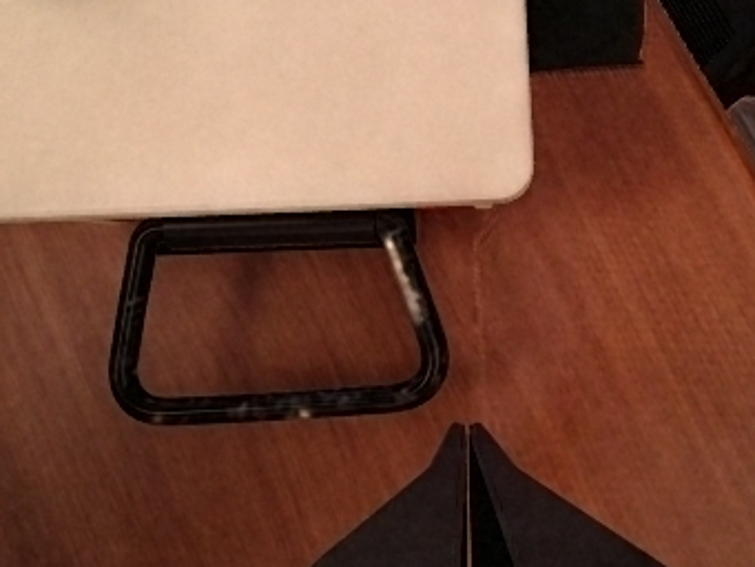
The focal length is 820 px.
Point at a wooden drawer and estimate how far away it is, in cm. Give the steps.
Location: (375, 227)
Endpoints: (115, 323), (438, 311)
Span in the image = sqrt((438 - 115)**2 + (323 - 311)**2) = 323 px
True span ~ 9.4 cm
Depth = focal length * true span / span in the image = 820 * 9.4 / 323 = 23.9 cm
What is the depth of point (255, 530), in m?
0.27
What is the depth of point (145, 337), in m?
0.28
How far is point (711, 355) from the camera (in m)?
0.27
